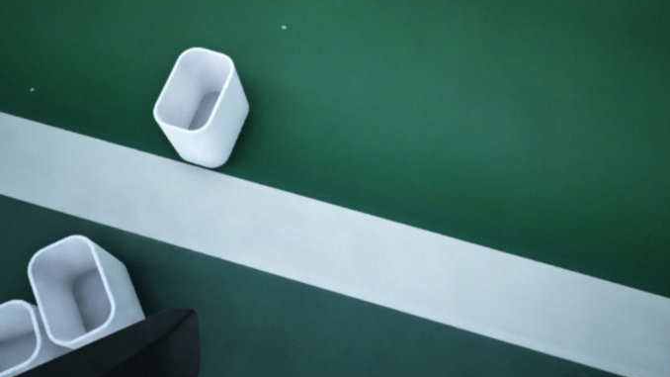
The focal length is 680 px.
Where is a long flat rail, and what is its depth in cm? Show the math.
Position in the image: (470, 278)
Endpoints: (358, 298), (381, 217)
Size in the image = √((381 − 358)² + (298 − 217)²) = 84 px
True size ≈ 4.0 cm
Depth = focal length × true size / size in the image = 680 × 4.0 / 84 = 32.4 cm
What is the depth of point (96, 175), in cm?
33.4
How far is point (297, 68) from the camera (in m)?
0.361
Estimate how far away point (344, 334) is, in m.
0.306
